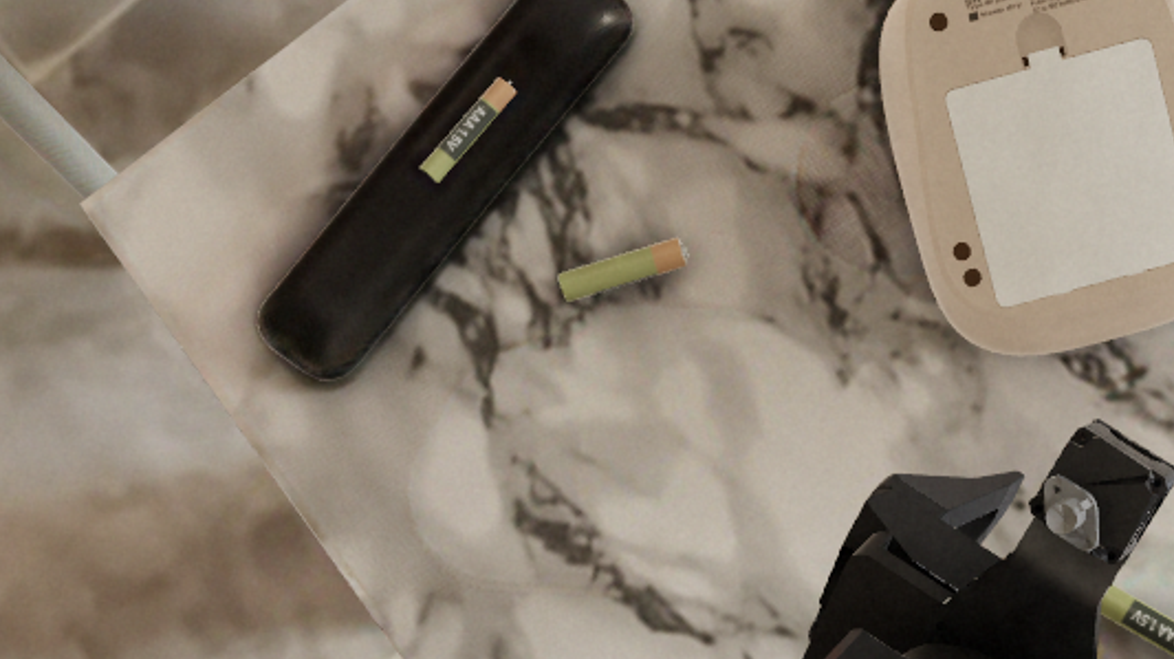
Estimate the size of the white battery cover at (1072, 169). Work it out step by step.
Actual span ≈ 7.5 cm
Endpoints: (1043, 51), (1101, 282)
Span in the image = √((1101 − 1043)² + (282 − 51)²) = 238 px
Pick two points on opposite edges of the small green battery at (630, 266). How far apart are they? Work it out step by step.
Actual span ≈ 4.4 cm
Endpoints: (562, 288), (686, 250)
Span in the image = √((686 − 562)² + (288 − 250)²) = 130 px
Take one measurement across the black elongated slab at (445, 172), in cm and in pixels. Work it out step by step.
Actual span ≈ 4.0 cm
Endpoints: (401, 135), (487, 207)
Span in the image = √((487 − 401)² + (207 − 135)²) = 112 px
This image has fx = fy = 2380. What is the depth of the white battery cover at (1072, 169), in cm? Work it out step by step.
Depth = focal length × actual span ÷ span in the image = 2380 × 7.5 ÷ 238 = 75.0 cm
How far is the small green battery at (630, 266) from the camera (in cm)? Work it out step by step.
Depth = focal length × actual span ÷ span in the image = 2380 × 4.4 ÷ 130 = 80.6 cm
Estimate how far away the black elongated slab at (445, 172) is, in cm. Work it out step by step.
Depth = focal length × actual span ÷ span in the image = 2380 × 4.0 ÷ 112 = 85.0 cm
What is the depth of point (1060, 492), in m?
0.567
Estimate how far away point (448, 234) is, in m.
0.811
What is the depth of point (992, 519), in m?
0.708
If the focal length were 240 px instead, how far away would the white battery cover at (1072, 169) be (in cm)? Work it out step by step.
Depth = focal length × actual span ÷ span in the image = 240 × 7.5 ÷ 238 = 7.6 cm
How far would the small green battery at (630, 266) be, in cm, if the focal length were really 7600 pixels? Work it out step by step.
Depth = focal length × actual span ÷ span in the image = 7600 × 4.4 ÷ 130 = 257.2 cm
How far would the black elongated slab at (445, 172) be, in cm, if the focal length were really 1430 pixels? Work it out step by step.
Depth = focal length × actual span ÷ span in the image = 1430 × 4.0 ÷ 112 = 51.1 cm
